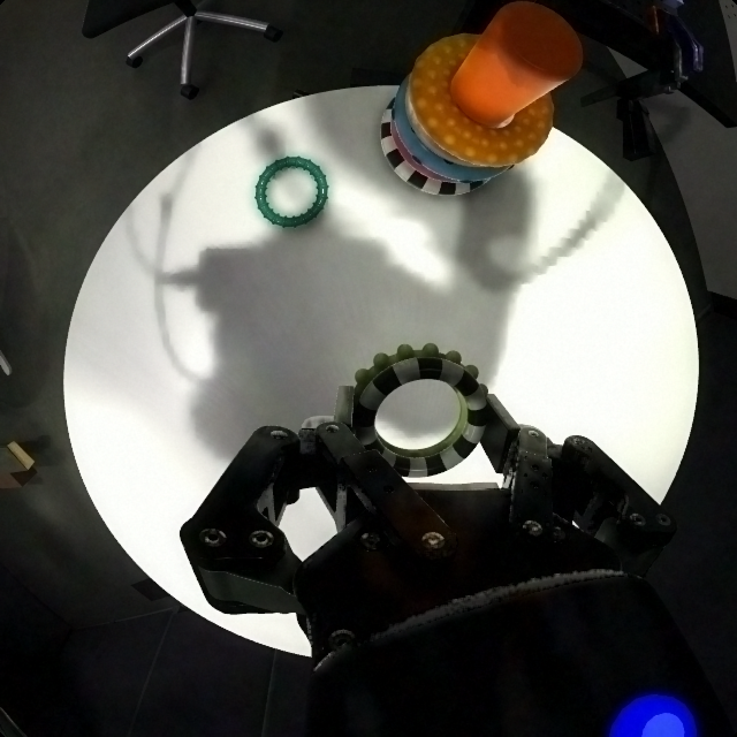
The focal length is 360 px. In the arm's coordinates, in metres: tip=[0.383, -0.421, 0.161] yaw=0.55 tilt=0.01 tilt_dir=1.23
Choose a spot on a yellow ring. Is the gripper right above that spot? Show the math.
Yellow ring: pixel (433, 84)
Going straight down, the gripper lands at: (390, 328)
Offset right in the picture ≈ -0.001 m
Offset up in the picture ≈ 0.167 m
Picture right, in the arm's axes = (cos(yaw), sin(yaw)) = (cos(0.55), sin(0.55)) = (0.853, 0.523)
Picture up, in the arm's axes = (-sin(yaw), cos(yaw)) = (-0.523, 0.853)
Move = offset right * picture right + offset up * picture up = -0.001 * (0.853, 0.523) + 0.167 * (-0.523, 0.853) = (-0.088, 0.142) m
New position = tip + move = (0.383, -0.421) + (-0.088, 0.142) = (0.295, -0.279) m
Distance to move = sqrt((-0.088)^2 + 0.142^2) = 0.167 m
Lined up (within 0.02 m)? 0.167 >= 0.02, so no
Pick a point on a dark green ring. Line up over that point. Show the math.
Dark green ring: pixel (260, 191)
Going straight down, the gripper lands at: (390, 328)
Offset right in the picture ≈ -0.118 m
Offset up in the picture ≈ 0.114 m
Picture right, in the arm's axes = (cos(yaw), sin(yaw)) = (cos(0.55), sin(0.55)) = (0.853, 0.523)
Picture up, in the arm's axes = (-sin(yaw), cos(yaw)) = (-0.523, 0.853)
Move = offset right * picture right + offset up * picture up = -0.118 * (0.853, 0.523) + 0.114 * (-0.523, 0.853) = (-0.160, 0.036) m
New position = tip + move = (0.383, -0.421) + (-0.160, 0.036) = (0.223, -0.385) m
Distance to move = sqrt((-0.160)^2 + 0.036^2) = 0.164 m
Already lined up (within 0.02 m)? 0.164 >= 0.02, so no
